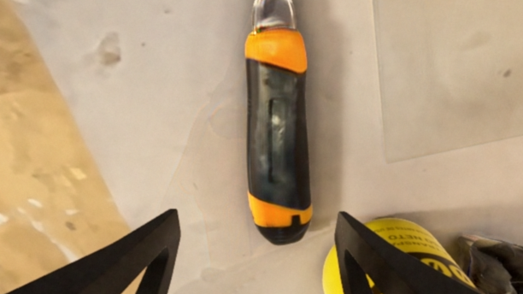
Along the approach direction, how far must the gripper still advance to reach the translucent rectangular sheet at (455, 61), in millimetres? Roughly 90mm.
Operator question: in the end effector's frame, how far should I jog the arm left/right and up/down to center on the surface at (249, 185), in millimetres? 9mm left; 28mm down.
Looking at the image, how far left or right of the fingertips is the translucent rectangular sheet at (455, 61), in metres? 0.119m right.
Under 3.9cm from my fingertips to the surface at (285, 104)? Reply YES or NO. NO.
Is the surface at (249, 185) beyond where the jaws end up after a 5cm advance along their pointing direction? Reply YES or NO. YES.
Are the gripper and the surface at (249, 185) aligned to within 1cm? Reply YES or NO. NO.
